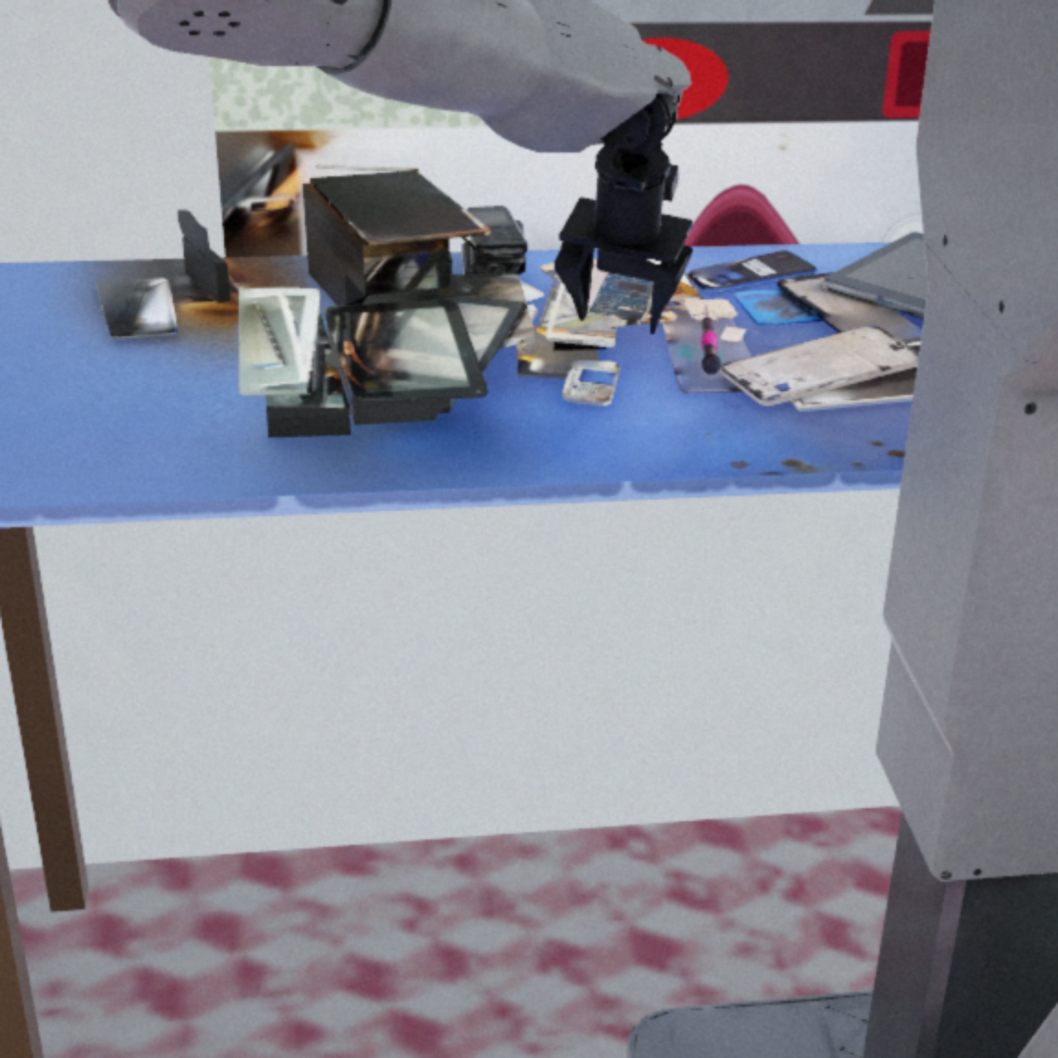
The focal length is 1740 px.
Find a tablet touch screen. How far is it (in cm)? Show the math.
Pixel: (368, 346)
Endpoints: (338, 355), (473, 347)
Span in pixels = √((473 − 338)² + (355 − 347)²) = 135 px
Real span ≈ 11.6 cm
Distance from the camera = focal length × real span / span in pixels = 1740 × 11.6 / 135 = 149.5 cm
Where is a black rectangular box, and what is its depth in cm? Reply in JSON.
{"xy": [393, 193], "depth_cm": 163.5}
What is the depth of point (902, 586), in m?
1.23
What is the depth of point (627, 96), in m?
1.31
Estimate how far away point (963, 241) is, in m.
1.08
